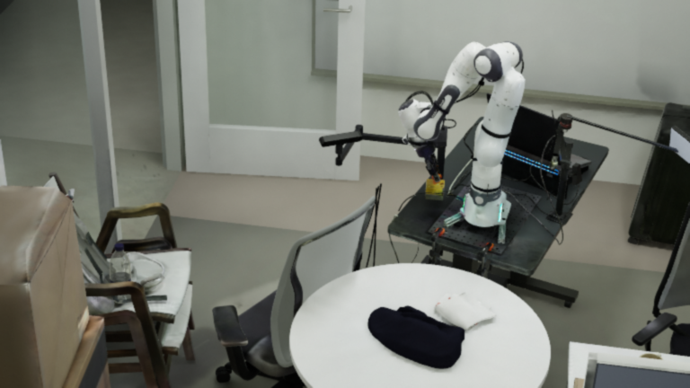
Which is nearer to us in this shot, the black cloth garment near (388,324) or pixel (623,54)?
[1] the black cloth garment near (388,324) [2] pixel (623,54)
[1]
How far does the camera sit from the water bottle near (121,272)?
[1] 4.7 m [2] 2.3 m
[1]
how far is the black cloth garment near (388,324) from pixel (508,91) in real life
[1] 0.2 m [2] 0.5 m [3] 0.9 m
[3]
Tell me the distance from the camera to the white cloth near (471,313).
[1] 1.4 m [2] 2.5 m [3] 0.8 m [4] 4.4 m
[4]
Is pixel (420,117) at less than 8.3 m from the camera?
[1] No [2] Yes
[2]
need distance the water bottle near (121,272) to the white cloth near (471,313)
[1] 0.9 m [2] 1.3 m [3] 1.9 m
[2]
